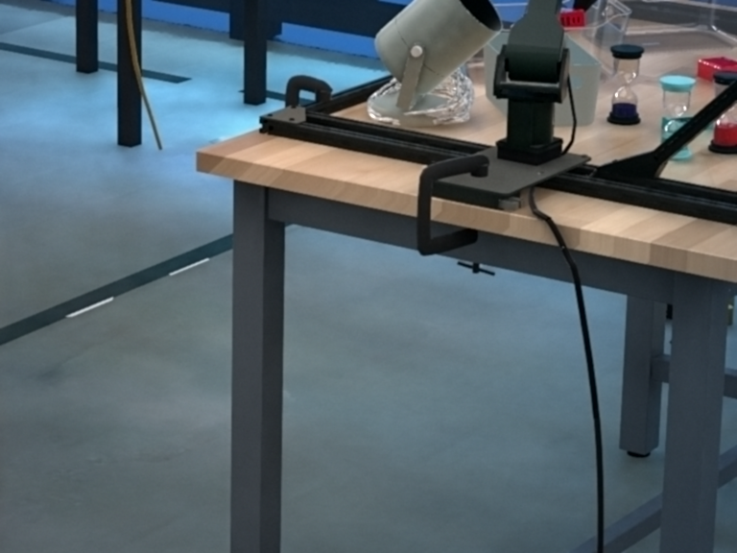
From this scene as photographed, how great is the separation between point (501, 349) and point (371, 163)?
1.710 metres

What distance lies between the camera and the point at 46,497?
462.9cm

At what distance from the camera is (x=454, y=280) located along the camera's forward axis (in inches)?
226.81

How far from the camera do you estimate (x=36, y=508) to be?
15.045ft

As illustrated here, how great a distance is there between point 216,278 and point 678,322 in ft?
7.844

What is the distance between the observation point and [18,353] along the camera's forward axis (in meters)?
5.286

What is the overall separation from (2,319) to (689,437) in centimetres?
227.0

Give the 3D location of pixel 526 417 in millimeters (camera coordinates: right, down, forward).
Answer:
(273, 243, 5030)

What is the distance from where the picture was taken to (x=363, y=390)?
5.141 meters

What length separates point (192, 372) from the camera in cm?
520.8

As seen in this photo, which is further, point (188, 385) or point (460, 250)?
point (188, 385)

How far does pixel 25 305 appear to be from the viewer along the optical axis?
555.1 centimetres

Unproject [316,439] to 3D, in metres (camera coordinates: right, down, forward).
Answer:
(-0.088, 0.274, 4.905)

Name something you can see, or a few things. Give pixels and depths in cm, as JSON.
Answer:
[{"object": "teal hourglass", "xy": [679, 95], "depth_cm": 371.6}, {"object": "grey-green cylinder", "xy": [443, 32], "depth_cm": 381.8}]

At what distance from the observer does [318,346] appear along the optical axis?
17.599 feet

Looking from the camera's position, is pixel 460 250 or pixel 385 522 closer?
pixel 460 250

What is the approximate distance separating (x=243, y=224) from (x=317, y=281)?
1967 mm

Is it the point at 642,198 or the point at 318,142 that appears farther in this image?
the point at 318,142
